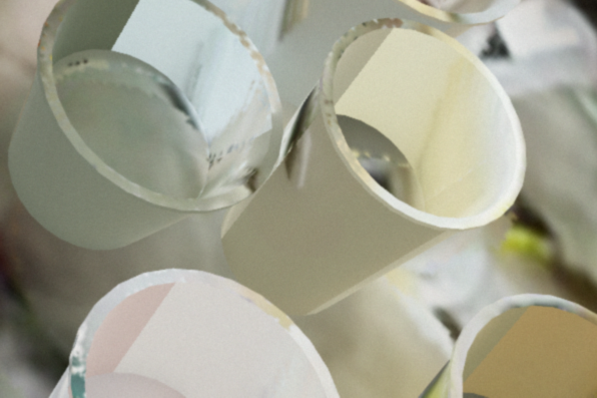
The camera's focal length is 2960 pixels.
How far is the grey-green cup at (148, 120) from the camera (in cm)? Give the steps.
True span ~ 8.5 cm
Endpoints: (30, 87), (278, 157)
Apparent span = sqrt((278 - 30)**2 + (157 - 87)**2) = 258 px
Distance = focal length * true span / apparent span = 2960 * 8.5 / 258 = 97.5 cm
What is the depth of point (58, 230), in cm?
98.8
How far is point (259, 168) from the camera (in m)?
0.973
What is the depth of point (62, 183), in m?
0.963
